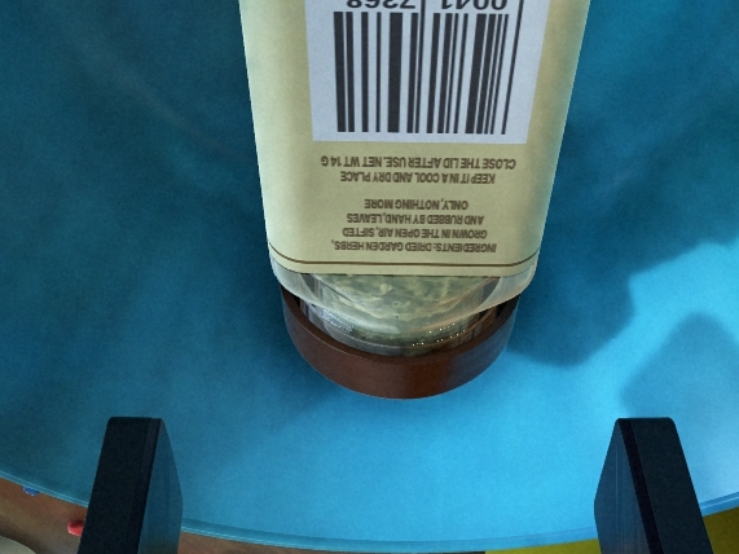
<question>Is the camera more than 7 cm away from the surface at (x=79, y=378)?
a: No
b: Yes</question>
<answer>b</answer>
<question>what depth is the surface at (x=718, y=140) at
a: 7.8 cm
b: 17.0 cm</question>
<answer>b</answer>
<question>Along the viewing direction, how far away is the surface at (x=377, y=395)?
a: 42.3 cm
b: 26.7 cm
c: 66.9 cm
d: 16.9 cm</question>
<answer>d</answer>
